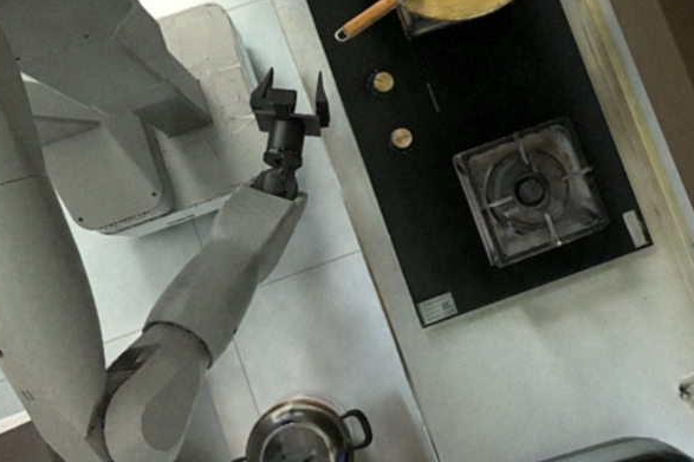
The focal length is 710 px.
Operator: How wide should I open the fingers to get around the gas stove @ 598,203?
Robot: 0.7 ft
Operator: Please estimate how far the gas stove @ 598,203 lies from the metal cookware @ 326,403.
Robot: 3.4 ft
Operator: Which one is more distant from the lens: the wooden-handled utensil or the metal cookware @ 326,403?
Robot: The metal cookware
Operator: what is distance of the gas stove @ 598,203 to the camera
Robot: 4.1 ft
